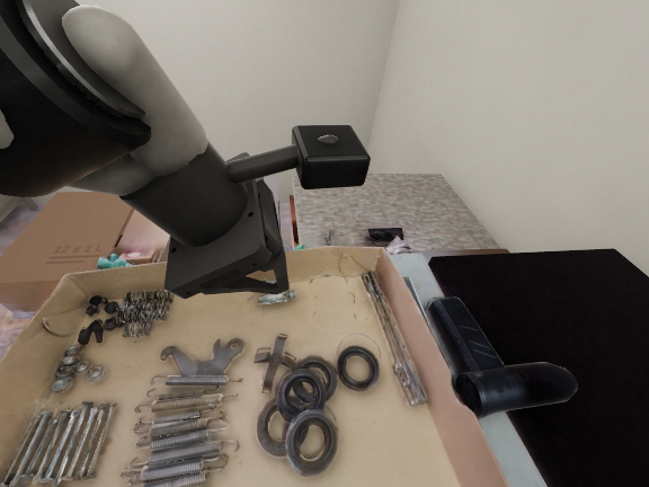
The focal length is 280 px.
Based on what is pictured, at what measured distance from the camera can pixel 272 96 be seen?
1515mm

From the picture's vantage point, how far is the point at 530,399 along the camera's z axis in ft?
0.861

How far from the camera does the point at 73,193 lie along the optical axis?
3.786ft

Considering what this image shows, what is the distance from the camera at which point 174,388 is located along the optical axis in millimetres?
265

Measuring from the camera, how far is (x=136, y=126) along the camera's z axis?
107mm

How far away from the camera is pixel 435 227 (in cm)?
77.9

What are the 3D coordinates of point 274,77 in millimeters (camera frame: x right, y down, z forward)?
(-254, -855, 1453)

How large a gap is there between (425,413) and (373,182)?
0.744 metres

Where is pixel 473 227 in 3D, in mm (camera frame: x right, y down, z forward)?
(422, -47, 795)

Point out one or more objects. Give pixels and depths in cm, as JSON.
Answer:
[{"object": "cardboard parts tray", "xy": [452, 441], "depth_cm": 24.4}, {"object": "black angular fixture", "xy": [510, 391], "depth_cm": 26.1}, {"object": "cross-shaped spring clip", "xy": [285, 360], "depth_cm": 28.8}, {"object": "coil springs", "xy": [140, 315], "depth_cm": 30.9}]

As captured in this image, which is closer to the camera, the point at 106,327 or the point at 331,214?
the point at 106,327

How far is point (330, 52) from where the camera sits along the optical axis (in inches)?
55.56

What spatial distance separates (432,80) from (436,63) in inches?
2.14

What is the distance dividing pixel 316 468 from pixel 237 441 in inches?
2.68

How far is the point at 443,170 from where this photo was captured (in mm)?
1016

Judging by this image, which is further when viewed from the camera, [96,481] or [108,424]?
[108,424]

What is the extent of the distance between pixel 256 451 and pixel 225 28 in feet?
5.276

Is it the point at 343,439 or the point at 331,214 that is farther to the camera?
the point at 331,214
